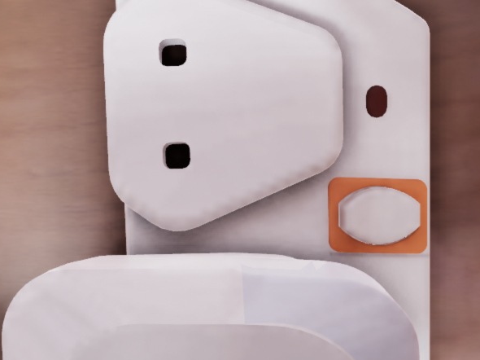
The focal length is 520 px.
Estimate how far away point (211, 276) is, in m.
0.080
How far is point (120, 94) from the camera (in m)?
0.098
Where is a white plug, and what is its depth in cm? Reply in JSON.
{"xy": [211, 68], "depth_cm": 9.7}
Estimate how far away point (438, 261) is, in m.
0.129
